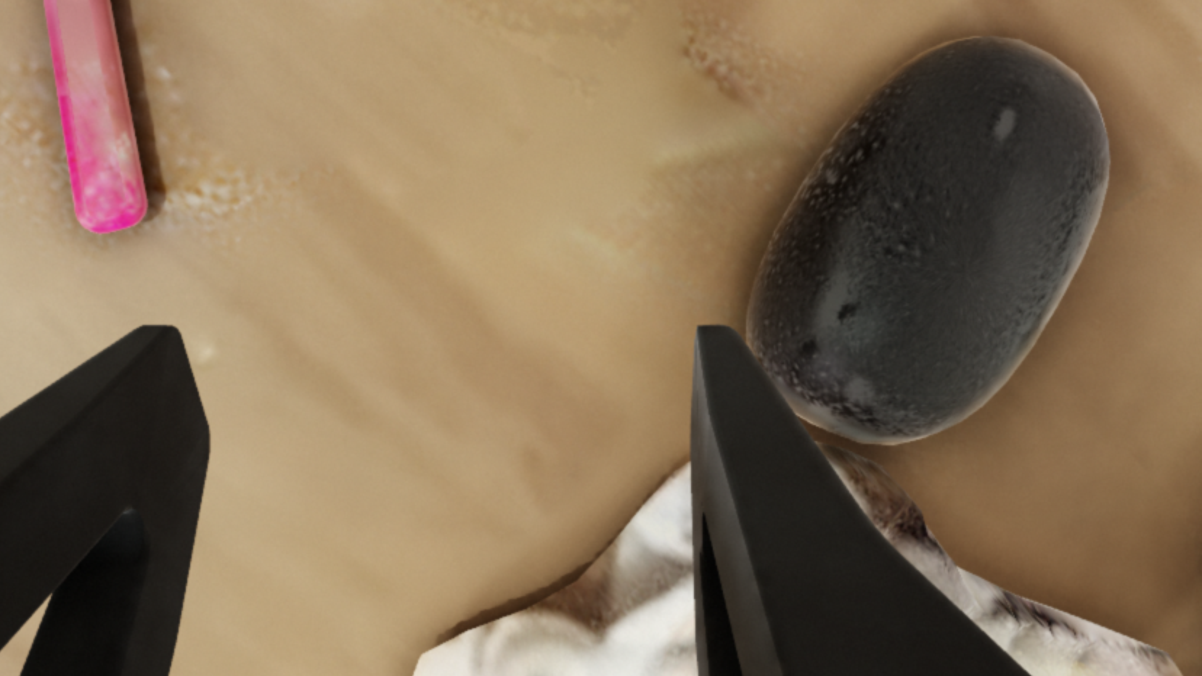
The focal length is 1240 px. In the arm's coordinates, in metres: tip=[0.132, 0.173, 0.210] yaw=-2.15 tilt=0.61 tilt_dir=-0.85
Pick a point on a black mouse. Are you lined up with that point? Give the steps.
Black mouse: pixel (961, 270)
Where the gripper would land, going straight down: (414, 235)
Error right in the image ≈ 0.109 m
Error up in the image ≈ -0.005 m
Image right, in the arm's axes = (cos(yaw), sin(yaw)) = (cos(-2.15), sin(-2.15)) = (-0.547, -0.837)
Image up, in the arm's axes = (-sin(yaw), cos(yaw)) = (0.837, -0.547)
Move = error right · image right + error up · image up = 0.109 · (-0.547, -0.837) + (-0.005) · (0.837, -0.547) = (-0.064, -0.088) m
Goal = tip + move = (0.132, 0.173) + (-0.064, -0.088) = (0.068, 0.085) m
Length of the move = √((-0.064)² + (-0.088)²) = 0.109 m
Lined up (within 0.02 m)? 0.109 ≥ 0.02, so no
